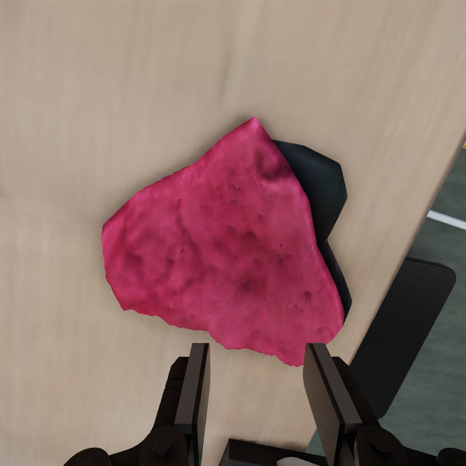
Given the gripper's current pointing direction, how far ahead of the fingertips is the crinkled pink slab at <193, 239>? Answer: 74 mm
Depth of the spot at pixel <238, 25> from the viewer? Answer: 163 mm
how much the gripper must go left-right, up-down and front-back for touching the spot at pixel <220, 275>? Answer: left: 19 mm, up: 4 mm, forward: 75 mm
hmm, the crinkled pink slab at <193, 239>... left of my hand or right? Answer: left
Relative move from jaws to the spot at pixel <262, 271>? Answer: right: 9 mm, up: 7 mm, forward: 74 mm
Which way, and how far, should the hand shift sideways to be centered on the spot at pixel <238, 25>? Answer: left: 7 mm
